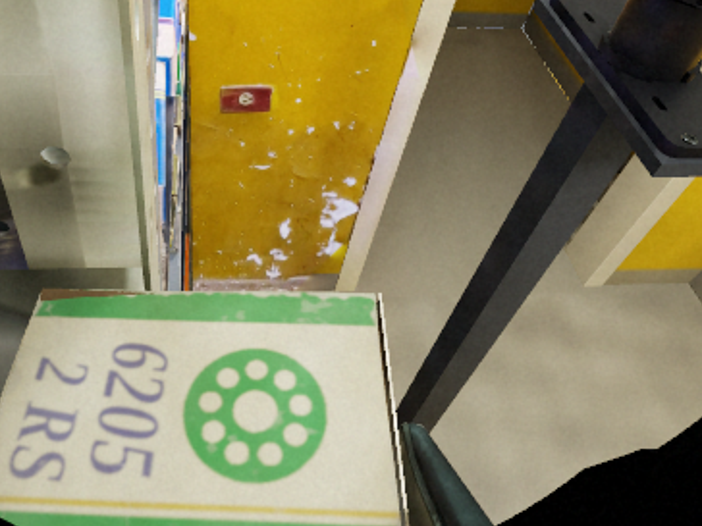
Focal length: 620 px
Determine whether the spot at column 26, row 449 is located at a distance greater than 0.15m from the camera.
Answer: No.
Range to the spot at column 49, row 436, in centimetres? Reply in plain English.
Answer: The z-distance from the camera to the spot at column 49, row 436 is 9.9cm.
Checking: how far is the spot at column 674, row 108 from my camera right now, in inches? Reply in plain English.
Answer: The z-distance from the camera to the spot at column 674, row 108 is 18.0in.
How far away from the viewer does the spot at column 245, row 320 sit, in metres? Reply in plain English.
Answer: From the viewpoint of this photo, the spot at column 245, row 320 is 0.117m away.
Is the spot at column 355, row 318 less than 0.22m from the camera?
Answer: Yes.
